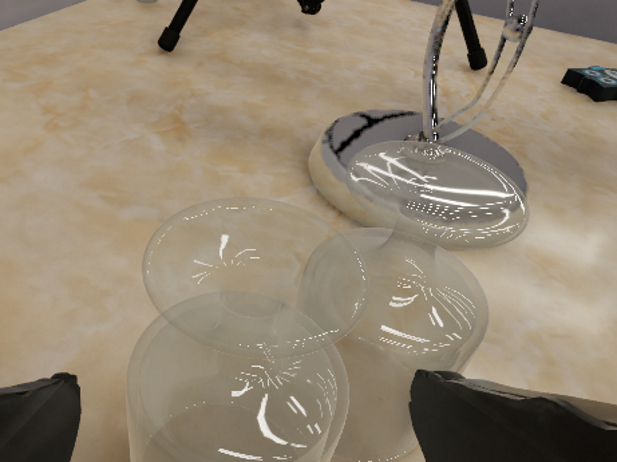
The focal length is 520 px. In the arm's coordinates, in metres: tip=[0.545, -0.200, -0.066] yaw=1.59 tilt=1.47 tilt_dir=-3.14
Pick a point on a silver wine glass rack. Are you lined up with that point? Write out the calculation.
Silver wine glass rack: pixel (515, 27)
Where the gripper would land if lowered vertically: (252, 400)
Gap right in the image ≈ 0.139 m
Gap up in the image ≈ 0.199 m
Image right, in the arm's axes = (cos(yaw), sin(yaw)) = (cos(1.59), sin(1.59)) = (-0.019, 1.000)
Image up, in the arm's axes = (-sin(yaw), cos(yaw)) = (-1.000, -0.019)
Move = gap right * image right + gap up * image up = 0.139 * (-0.019, 1.000) + 0.199 * (-1.000, -0.019) = (-0.202, 0.135) m
Target = tip + move = (0.545, -0.200) + (-0.202, 0.135) = (0.343, -0.065) m
Distance to move = sqrt((-0.202)^2 + 0.135^2) = 0.243 m
Lined up (within 0.02 m)? 0.243 >= 0.02, so no
